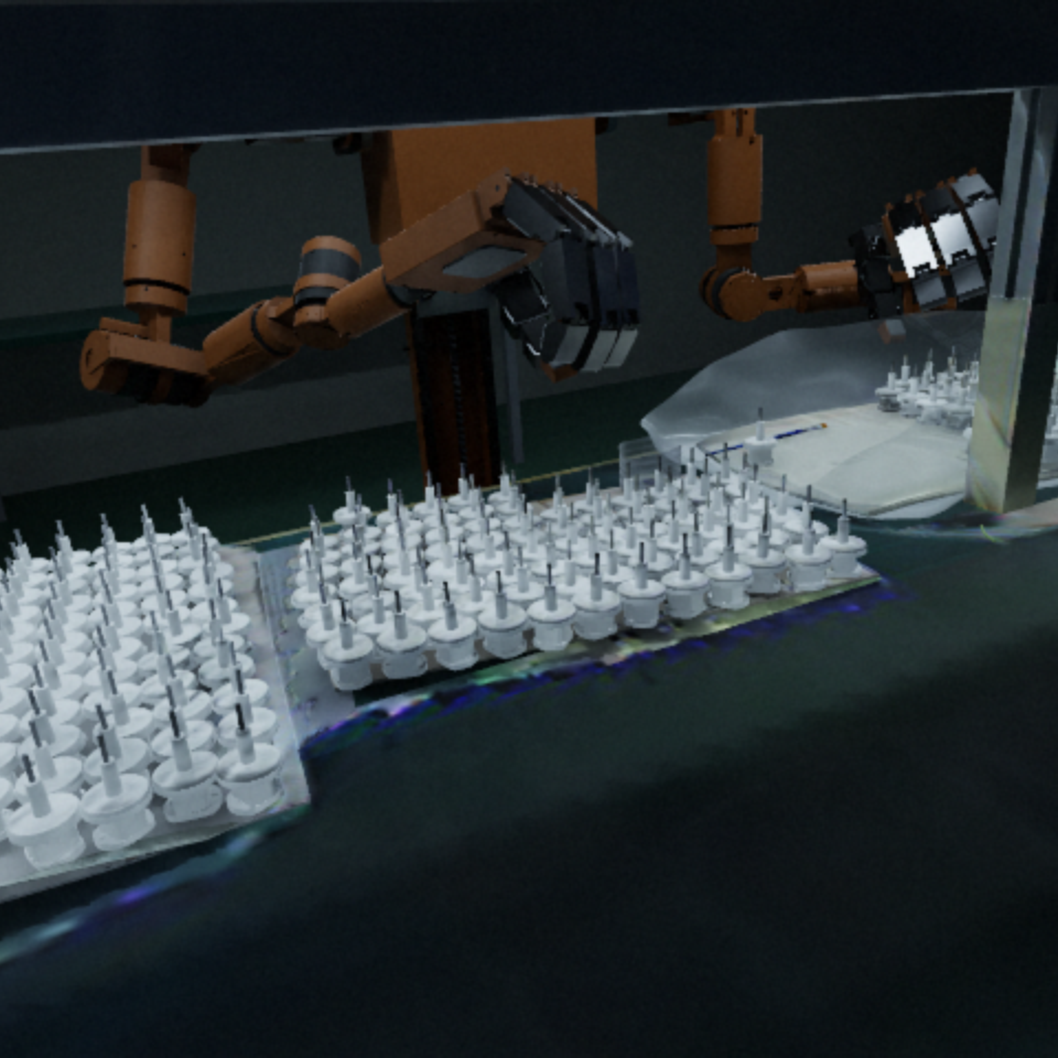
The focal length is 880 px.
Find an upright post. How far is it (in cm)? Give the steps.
Position in the image: (1006, 457)
Edge pixels: (992, 511), (1057, 86)
Span in pixels = sqrt((1057 - 992)^2 + (511 - 86)^2) = 430 px
Real span ≈ 34.6 cm
Distance from the camera = focal length * real span / span in pixels = 880 * 34.6 / 430 = 70.8 cm
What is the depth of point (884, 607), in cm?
64.9
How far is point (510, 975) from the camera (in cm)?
37.5
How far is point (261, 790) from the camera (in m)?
0.481
